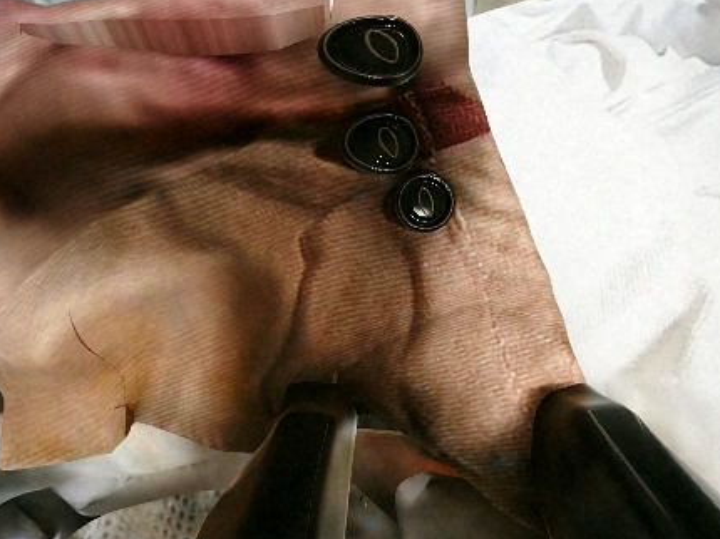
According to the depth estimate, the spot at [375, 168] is 77 mm from the camera.
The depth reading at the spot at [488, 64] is 168 mm.
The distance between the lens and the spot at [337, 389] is 91 mm.
